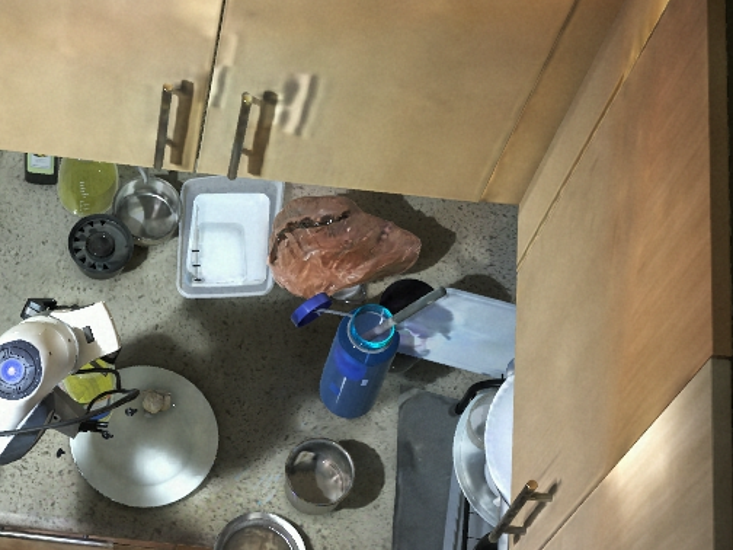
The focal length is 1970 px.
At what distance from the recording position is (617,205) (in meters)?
2.025

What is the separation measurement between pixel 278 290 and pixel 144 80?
846mm

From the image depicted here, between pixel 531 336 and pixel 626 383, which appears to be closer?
pixel 626 383

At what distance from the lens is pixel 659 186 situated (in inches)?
73.59

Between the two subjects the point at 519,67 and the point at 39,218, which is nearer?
the point at 519,67

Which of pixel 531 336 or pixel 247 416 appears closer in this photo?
pixel 531 336

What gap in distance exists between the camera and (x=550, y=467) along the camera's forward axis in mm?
2194

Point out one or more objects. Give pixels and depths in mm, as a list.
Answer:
- wooden panel (650,198): 1896 mm
- drying mat (416,444): 3021 mm
- silver container (325,473): 2981 mm

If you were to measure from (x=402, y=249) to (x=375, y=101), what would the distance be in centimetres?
74.7

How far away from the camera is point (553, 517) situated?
2.152 m

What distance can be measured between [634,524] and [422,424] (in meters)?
1.233

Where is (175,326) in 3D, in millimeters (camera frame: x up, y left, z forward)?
(-80, 296, 3038)

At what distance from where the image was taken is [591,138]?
7.148 ft

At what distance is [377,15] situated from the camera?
84.21 inches

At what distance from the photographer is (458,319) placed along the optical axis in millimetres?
2770

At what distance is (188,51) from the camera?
7.301 feet

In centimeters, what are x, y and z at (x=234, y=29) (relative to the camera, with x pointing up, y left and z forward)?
(27.2, 14.6, 217.8)

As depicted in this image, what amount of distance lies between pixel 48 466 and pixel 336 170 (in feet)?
2.452
